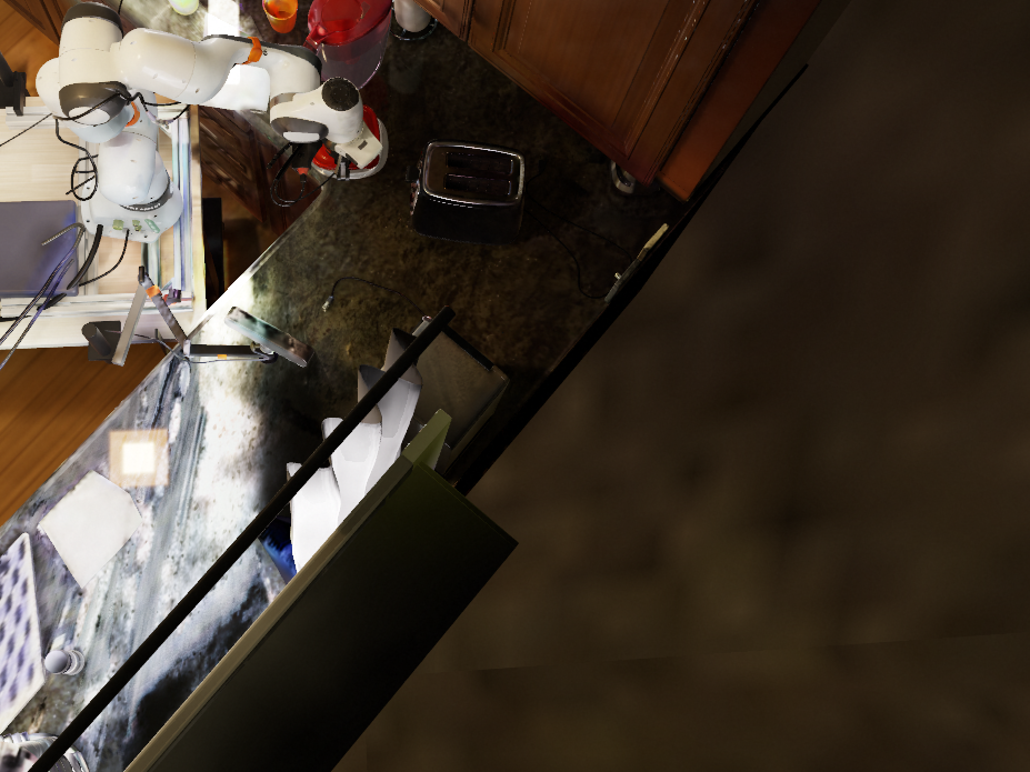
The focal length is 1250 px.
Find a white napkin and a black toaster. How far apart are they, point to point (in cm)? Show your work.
White napkin: pixel (97, 529), depth ~ 257.3 cm
Black toaster: pixel (492, 196), depth ~ 263.6 cm
Gap in the image plane ~ 107.3 cm
Depth gap = 263.6 - 257.3 = 6.3 cm
Total distance = sqrt(gap in the image plane**2 + depth gap**2) = sqrt(107.3**2 + 6.3**2) = 107.5 cm
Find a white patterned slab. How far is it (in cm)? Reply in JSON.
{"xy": [9, 648], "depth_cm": 248.1}
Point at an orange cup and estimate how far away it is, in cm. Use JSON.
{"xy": [283, 4], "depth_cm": 288.6}
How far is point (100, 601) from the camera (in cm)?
253.9
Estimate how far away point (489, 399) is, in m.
2.34
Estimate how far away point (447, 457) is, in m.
2.40
